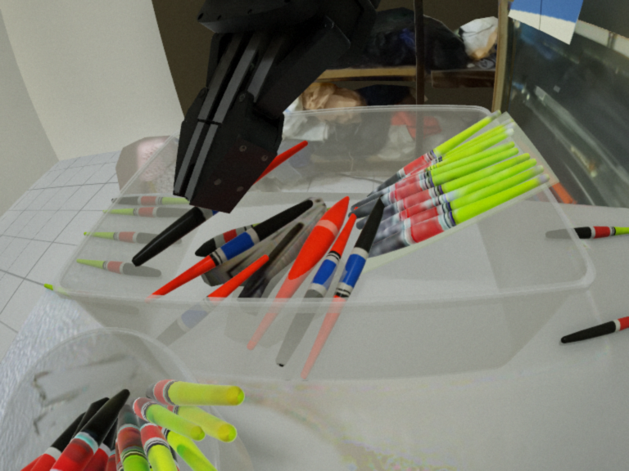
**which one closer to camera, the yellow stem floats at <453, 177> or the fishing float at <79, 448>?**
The fishing float

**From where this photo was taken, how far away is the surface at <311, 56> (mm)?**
Approximately 124 mm

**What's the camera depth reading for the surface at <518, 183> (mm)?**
Approximately 132 mm

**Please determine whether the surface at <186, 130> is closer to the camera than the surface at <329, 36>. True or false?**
False

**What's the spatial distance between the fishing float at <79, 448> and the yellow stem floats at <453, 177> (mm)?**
Approximately 213 mm

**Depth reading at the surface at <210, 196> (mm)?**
Approximately 145 mm

